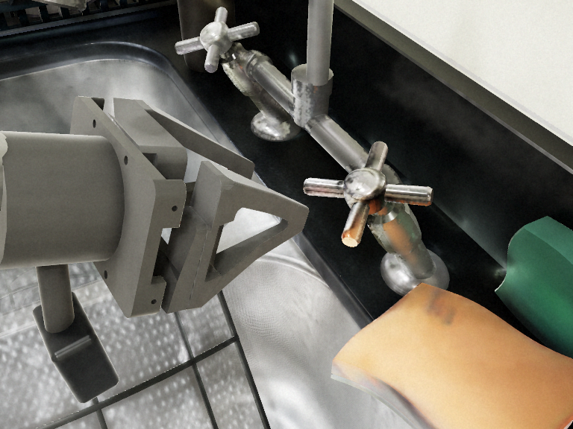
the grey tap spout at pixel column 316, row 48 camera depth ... 349 millimeters
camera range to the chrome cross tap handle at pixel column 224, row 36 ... 429 millimeters
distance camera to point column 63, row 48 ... 635 millimeters
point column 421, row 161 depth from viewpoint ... 441 millimeters
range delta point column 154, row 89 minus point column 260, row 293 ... 223 millimeters
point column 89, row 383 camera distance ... 281 millimeters
